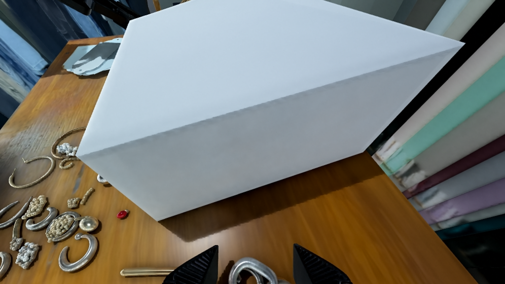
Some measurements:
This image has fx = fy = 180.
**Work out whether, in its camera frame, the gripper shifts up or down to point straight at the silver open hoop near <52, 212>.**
Up.

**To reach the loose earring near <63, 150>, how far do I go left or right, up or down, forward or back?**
Left: 10.6 inches, up: 3.7 inches, forward: 3.4 inches.

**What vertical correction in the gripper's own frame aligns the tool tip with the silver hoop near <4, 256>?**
Down: 0.4 inches.

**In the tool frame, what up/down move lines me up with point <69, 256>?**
Down: 0.5 inches.

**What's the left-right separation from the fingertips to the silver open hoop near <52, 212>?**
Left: 8.9 inches.

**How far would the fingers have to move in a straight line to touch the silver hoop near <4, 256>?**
Approximately 9.7 inches.

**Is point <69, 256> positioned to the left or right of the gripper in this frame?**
Left.

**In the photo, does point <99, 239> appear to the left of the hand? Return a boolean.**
True

